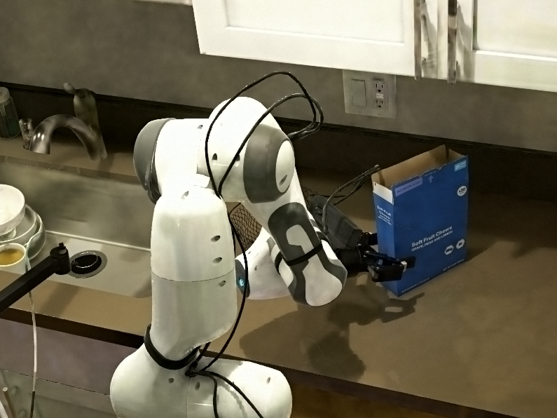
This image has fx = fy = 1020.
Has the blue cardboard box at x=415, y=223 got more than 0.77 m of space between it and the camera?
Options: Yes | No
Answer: Yes
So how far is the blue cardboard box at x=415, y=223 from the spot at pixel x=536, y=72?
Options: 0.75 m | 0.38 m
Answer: 0.38 m
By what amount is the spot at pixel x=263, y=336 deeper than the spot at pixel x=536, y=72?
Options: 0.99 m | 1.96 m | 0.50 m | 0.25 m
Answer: 0.25 m
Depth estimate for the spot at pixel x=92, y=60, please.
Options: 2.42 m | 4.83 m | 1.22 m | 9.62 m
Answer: 2.42 m
